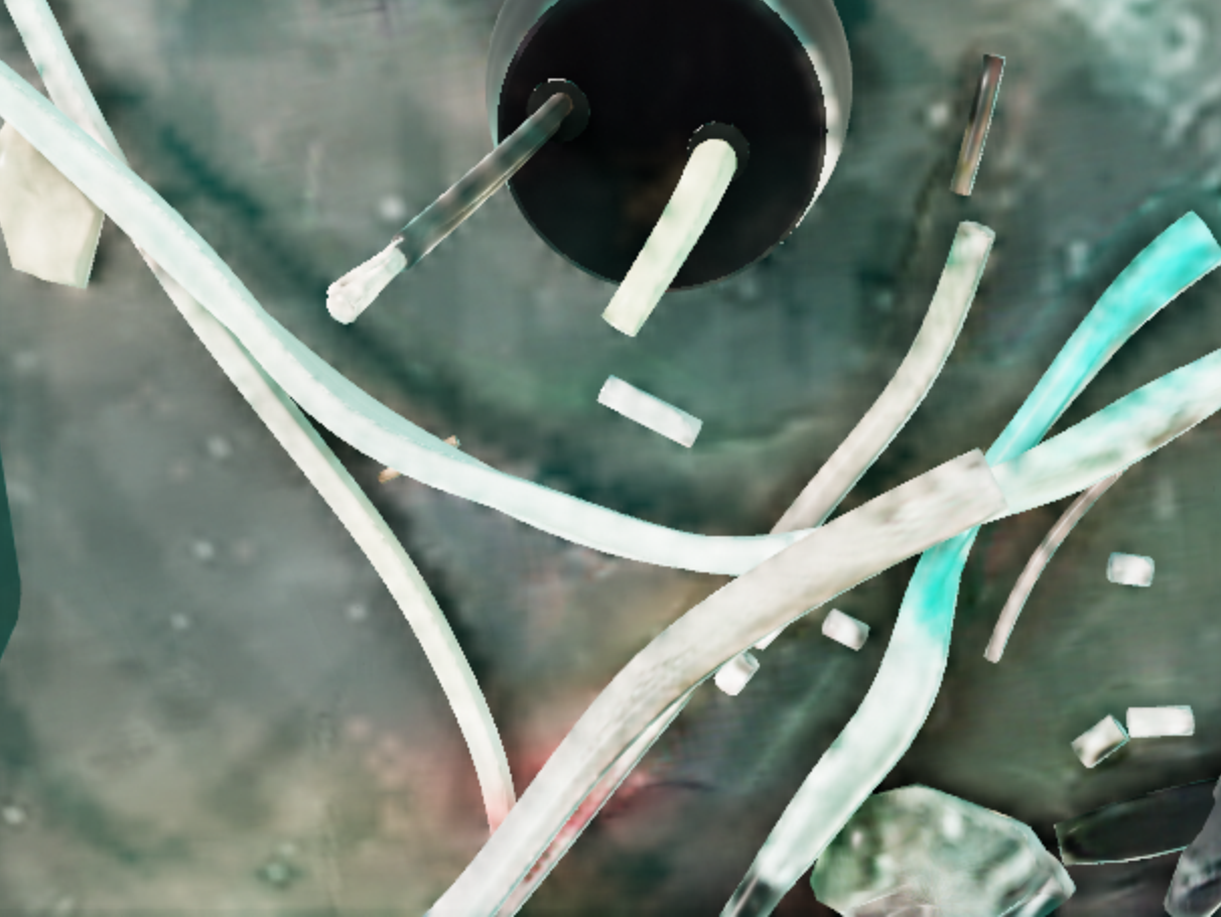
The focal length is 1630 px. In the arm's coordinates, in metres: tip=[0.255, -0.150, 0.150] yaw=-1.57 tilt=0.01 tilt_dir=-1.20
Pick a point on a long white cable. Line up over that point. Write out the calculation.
Long white cable: pixel (561, 789)
Spot straight below the gripper: (673, 246)
Error right in the picture ≈ -0.014 m
Error up in the picture ≈ -0.074 m
Picture right, in the arm's axes = (cos(yaw), sin(yaw)) = (cos(-1.57), sin(-1.57)) = (0.001, -1.000)
Picture up, in the arm's axes = (-sin(yaw), cos(yaw)) = (1.000, 0.001)
Move = error right · picture right + error up · picture up = -0.014 · (0.001, -1.000) + (-0.074) · (1.000, 0.001) = (-0.074, 0.014) m
Target = tip + move = (0.255, -0.150) + (-0.074, 0.014) = (0.181, -0.136) m
Length of the move = √((-0.074)² + 0.014²) = 0.075 m
Lined up to begin with (within 0.02 m)? 0.075 ≥ 0.02, so no
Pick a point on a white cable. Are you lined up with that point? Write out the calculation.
White cable: pixel (125, 194)
Spot straight below the gripper: (673, 246)
Error right in the picture ≈ -0.063 m
Error up in the picture ≈ -0.004 m
Picture right, in the arm's axes = (cos(yaw), sin(yaw)) = (cos(-1.57), sin(-1.57)) = (0.001, -1.000)
Picture up, in the arm's axes = (-sin(yaw), cos(yaw)) = (1.000, 0.001)
Move = error right · picture right + error up · picture up = -0.063 · (0.001, -1.000) + (-0.004) · (1.000, 0.001) = (-0.004, 0.063) m
Target = tip + move = (0.255, -0.150) + (-0.004, 0.063) = (0.251, -0.087) m
Length of the move = √((-0.004)² + 0.063²) = 0.063 m
Lined up (within 0.02 m)? 0.063 ≥ 0.02, so no
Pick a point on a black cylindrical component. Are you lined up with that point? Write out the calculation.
Black cylindrical component: pixel (657, 17)
Spot straight below the gripper: (673, 246)
Error right in the picture ≈ -0.001 m
Error up in the picture ≈ 0.019 m
Picture right, in the arm's axes = (cos(yaw), sin(yaw)) = (cos(-1.57), sin(-1.57)) = (0.001, -1.000)
Picture up, in the arm's axes = (-sin(yaw), cos(yaw)) = (1.000, 0.001)
Move = error right · picture right + error up · picture up = -0.001 · (0.001, -1.000) + 0.019 · (1.000, 0.001) = (0.019, 0.001) m
Target = tip + move = (0.255, -0.150) + (0.019, 0.001) = (0.274, -0.149) m
Length of the move = √(0.019² + 0.001²) = 0.019 m
Lined up (within 0.02 m)? 0.019 < 0.02, so yes
